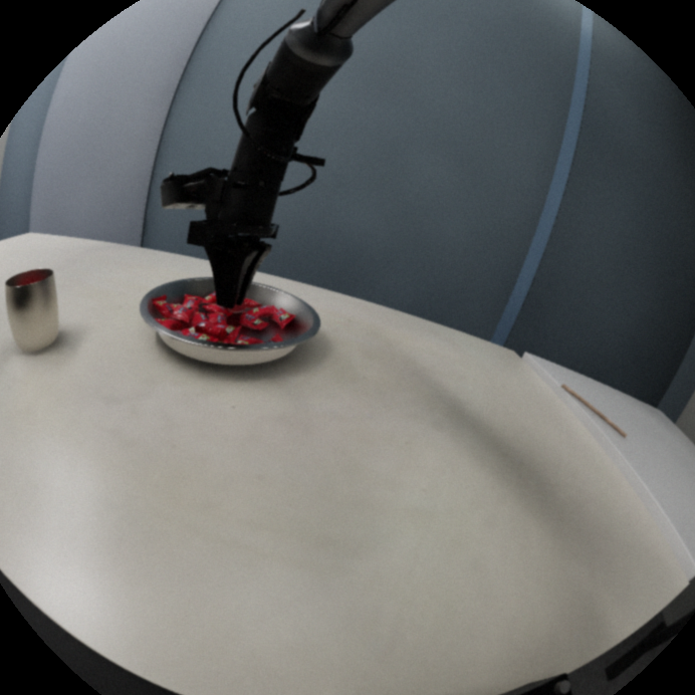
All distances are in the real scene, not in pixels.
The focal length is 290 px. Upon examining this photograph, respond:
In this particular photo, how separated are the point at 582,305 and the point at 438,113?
2.977ft

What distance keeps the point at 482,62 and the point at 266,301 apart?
3.582 feet

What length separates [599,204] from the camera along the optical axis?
2.388 feet

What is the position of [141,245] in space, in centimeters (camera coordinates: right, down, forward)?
(-81.9, -41.2, 90.3)

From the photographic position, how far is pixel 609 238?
775 mm

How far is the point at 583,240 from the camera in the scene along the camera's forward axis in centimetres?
80.0

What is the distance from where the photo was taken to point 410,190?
0.812 metres

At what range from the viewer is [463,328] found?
99.0cm

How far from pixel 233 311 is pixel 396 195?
0.682 m

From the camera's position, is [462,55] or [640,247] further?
[640,247]

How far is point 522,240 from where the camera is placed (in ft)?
2.750

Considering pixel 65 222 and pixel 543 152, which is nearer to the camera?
pixel 543 152

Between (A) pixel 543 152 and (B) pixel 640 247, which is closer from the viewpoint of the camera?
(A) pixel 543 152

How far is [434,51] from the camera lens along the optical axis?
581 mm

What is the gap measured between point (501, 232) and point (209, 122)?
3.567ft

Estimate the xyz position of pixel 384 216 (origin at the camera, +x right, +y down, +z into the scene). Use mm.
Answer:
(113, -417, 854)

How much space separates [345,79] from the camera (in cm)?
65.9
